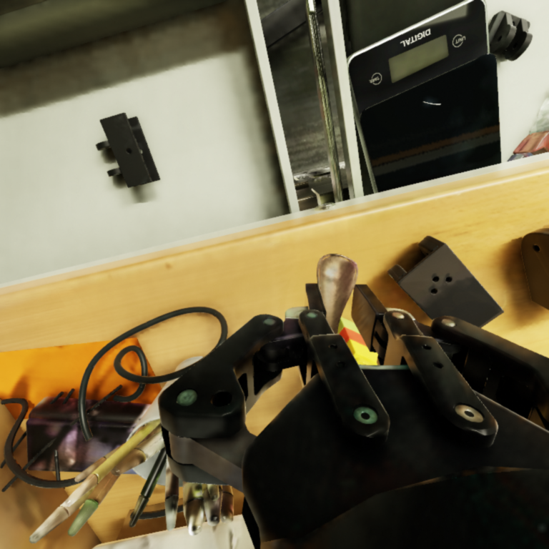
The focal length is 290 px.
How much distance lies between the dark grey rectangular block at column 447, row 286 and the black bracket at column 143, row 166, point to point in cm?
Answer: Around 34 centimetres
distance the pen at column 161, row 455 and the spot at pixel column 386, row 377
I need it in cm.
Answer: Around 23 centimetres
Need depth of the pen at column 161, row 455 from the camera. I need it in cm.
Answer: Around 24 centimetres
Looking at this photo, what's the depth of the black bracket at column 143, row 166 in cm?
Answer: Around 34 centimetres
How much farther from the camera is the spot at pixel column 205, row 302 than the dark grey rectangular block at column 447, row 286 in cm?
Answer: Around 5 centimetres
Give me the depth of the spot at pixel column 377, row 424. I need it in cm.
Answer: Around 7 centimetres
Tell me the distance from the viewpoint to the spot at pixel column 237, row 86. I need it in cm.
Answer: Around 35 centimetres
Tell me the distance from the camera to the spot at pixel column 386, row 377. I need it in cm.
Answer: Around 9 centimetres
